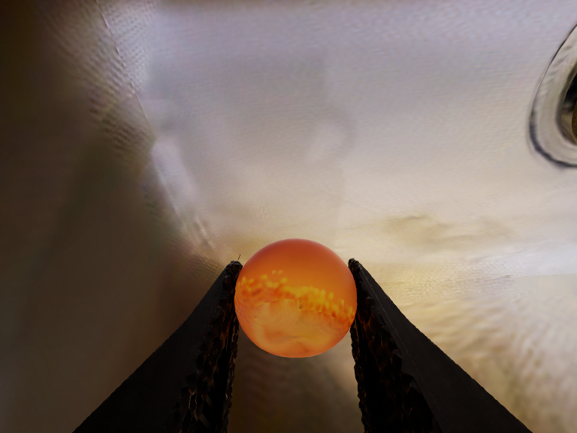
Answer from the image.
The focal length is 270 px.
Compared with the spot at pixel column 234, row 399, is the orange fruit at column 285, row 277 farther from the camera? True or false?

False

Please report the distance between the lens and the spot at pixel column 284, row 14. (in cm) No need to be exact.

10 cm

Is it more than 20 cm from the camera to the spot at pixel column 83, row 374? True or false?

False

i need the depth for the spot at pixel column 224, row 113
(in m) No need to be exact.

0.13 m

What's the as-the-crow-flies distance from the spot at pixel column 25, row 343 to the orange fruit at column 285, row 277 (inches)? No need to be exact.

3 in

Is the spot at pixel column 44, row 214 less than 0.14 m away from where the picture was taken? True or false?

True

